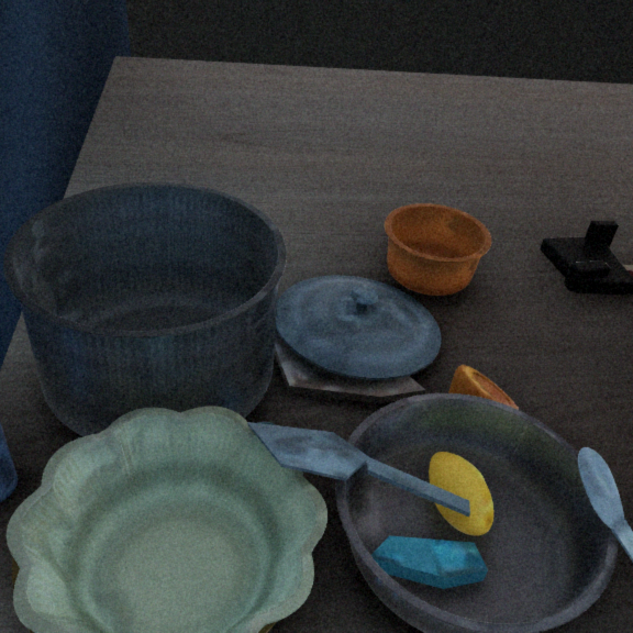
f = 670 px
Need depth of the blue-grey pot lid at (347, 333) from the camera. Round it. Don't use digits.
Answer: Fourteen inches
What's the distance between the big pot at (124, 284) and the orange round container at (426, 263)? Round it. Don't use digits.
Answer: Seven inches
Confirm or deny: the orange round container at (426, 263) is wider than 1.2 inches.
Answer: Yes
